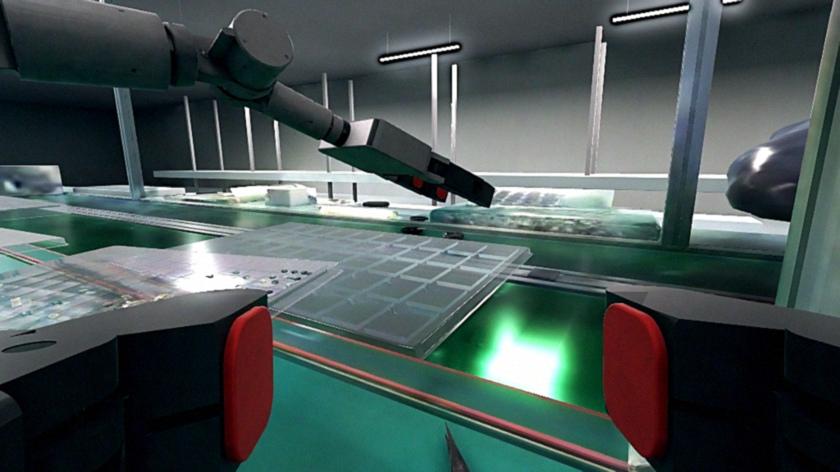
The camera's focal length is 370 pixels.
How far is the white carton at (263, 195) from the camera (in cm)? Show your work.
Real span: about 27.0 cm
Edges: (236, 197), (315, 194)
Apparent span = sqrt((315 - 236)^2 + (197 - 194)^2) = 79 px
Distance from the camera = focal length * real span / apparent span = 370 * 27.0 / 79 = 126.5 cm
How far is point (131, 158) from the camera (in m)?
1.561
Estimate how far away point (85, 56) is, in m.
0.317
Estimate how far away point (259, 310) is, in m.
0.099
